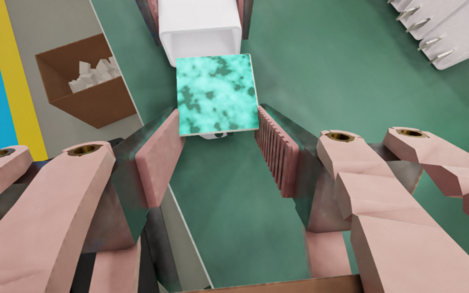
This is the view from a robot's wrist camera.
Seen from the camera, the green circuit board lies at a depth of 10 centimetres.
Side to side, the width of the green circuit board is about 4 centimetres.
